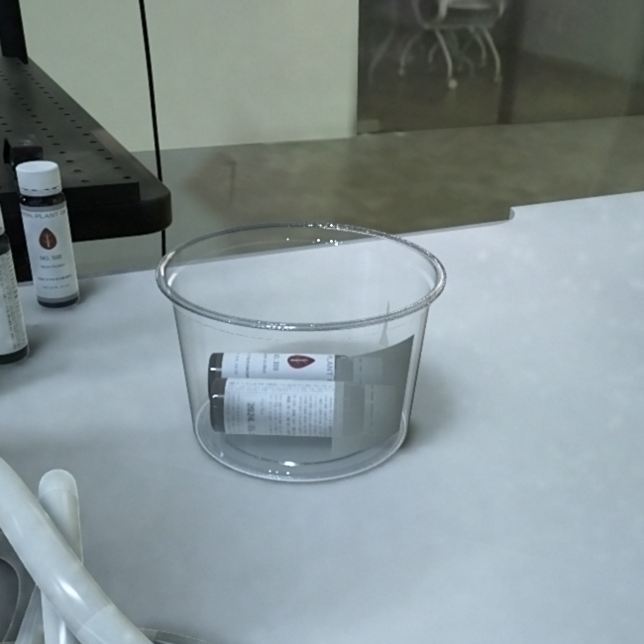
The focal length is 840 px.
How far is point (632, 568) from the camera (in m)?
0.300
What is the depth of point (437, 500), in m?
0.332
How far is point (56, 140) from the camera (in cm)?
70.9
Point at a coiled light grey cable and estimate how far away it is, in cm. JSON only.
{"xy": [89, 639], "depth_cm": 13.9}
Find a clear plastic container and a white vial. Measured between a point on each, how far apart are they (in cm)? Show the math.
Clear plastic container: pixel (266, 297), depth ≈ 39.9 cm
White vial: pixel (39, 218), depth ≈ 45.3 cm
Gap across the image ≈ 13.7 cm
Depth gap = 45.3 - 39.9 = 5.4 cm
Straight-line distance = √(gap across the image² + depth gap²) = √(13.7² + 5.4²) = 14.7 cm
